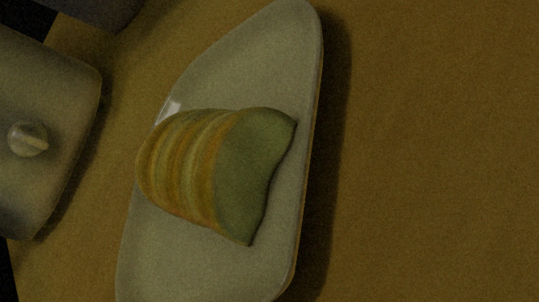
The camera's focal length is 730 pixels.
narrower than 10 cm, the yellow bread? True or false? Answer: true
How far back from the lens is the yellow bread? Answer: It's roughly 29.4 cm from the lens.
